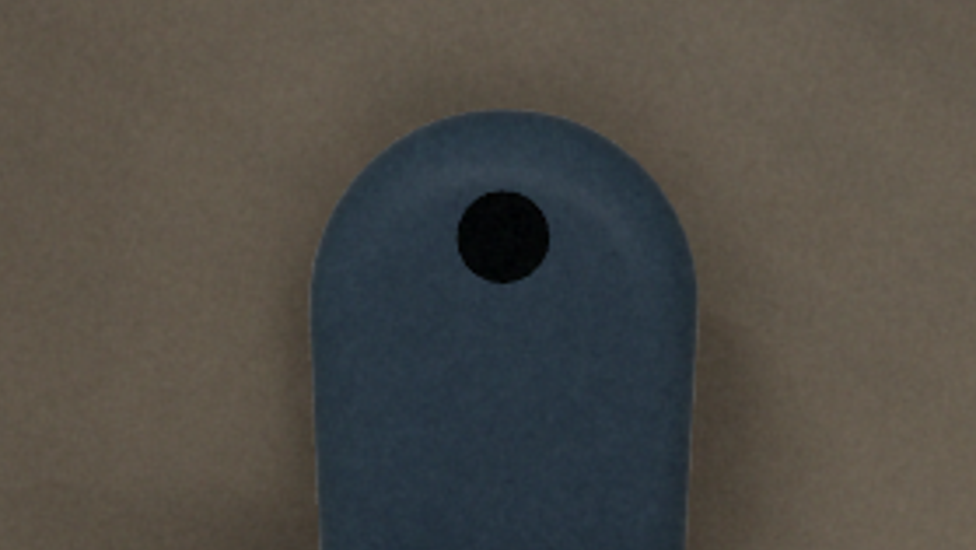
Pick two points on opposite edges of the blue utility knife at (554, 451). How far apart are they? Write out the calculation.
True size: about 2.8 cm
Edge pixels: (314, 451), (691, 451)
Size in pixels = 691 - 314 = 377 px
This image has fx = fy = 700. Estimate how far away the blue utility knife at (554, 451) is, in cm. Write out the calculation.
Depth = focal length * true size / size in pixels = 700 * 2.8 / 377 = 5.2 cm
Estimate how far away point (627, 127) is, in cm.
7.7
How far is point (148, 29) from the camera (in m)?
0.07
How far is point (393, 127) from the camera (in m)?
0.08
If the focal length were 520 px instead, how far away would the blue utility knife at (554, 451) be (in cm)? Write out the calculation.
Depth = focal length * true size / size in pixels = 520 * 2.8 / 377 = 3.9 cm
